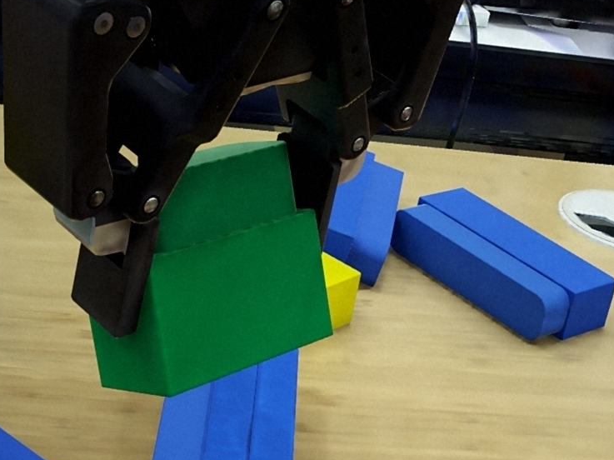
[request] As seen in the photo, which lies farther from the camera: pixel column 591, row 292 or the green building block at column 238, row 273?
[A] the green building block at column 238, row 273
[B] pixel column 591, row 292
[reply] B
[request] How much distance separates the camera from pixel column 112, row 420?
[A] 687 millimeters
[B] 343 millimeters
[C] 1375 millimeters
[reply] A
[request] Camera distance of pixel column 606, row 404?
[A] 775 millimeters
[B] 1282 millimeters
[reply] A
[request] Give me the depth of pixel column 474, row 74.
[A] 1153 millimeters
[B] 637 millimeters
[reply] A
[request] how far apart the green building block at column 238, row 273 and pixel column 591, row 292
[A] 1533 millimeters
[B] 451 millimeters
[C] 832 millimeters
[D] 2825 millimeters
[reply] B
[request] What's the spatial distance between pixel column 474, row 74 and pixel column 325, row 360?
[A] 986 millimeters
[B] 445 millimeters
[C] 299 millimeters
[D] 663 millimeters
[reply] B
